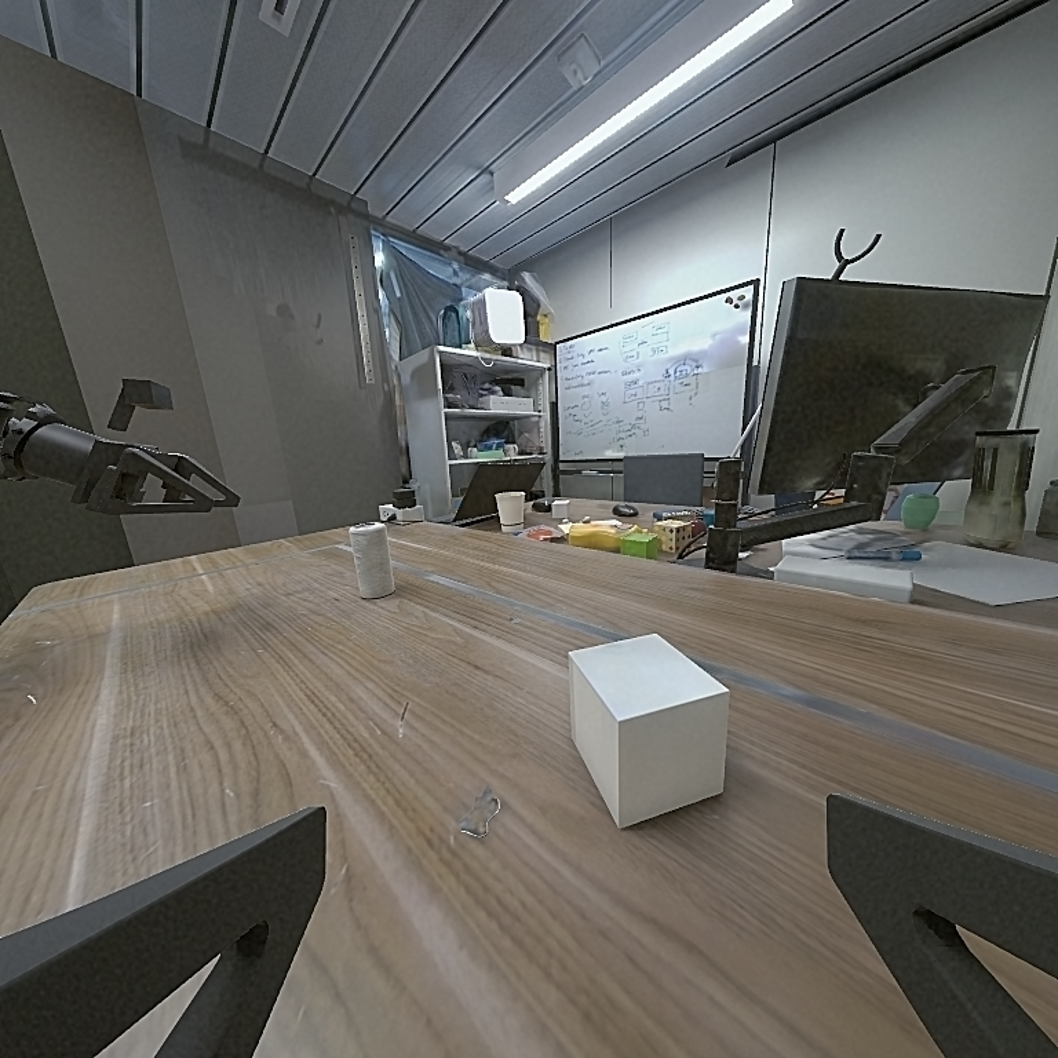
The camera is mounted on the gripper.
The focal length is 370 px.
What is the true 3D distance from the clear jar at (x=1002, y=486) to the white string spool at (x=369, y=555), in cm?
About 109.2 cm, straight-line.

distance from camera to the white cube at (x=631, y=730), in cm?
I'd estimate 18.0 cm.

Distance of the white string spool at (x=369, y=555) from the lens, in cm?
The depth is 50.5 cm.

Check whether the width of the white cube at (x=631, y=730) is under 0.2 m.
yes

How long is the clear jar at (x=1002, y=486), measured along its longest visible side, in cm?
around 21.2 cm

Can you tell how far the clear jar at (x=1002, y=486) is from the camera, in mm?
Around 664 mm.

